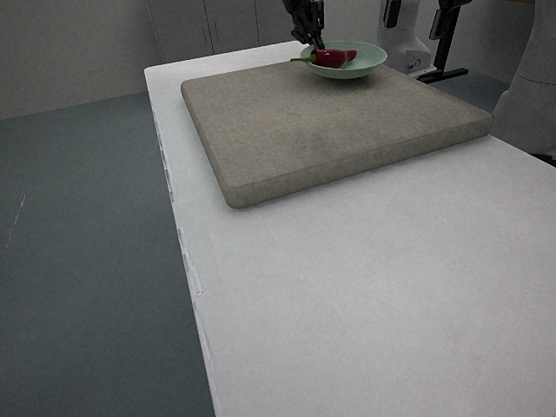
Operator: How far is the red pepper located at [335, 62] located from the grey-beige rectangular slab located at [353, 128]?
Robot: 224 mm
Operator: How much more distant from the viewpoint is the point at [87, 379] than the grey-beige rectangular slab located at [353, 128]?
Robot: 488 mm
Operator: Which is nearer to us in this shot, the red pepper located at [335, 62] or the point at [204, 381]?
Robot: the red pepper located at [335, 62]
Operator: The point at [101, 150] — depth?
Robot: 2222 mm
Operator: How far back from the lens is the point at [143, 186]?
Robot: 1860 mm
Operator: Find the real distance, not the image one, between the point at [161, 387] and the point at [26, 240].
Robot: 1128 mm
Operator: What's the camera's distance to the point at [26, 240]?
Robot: 1580 mm
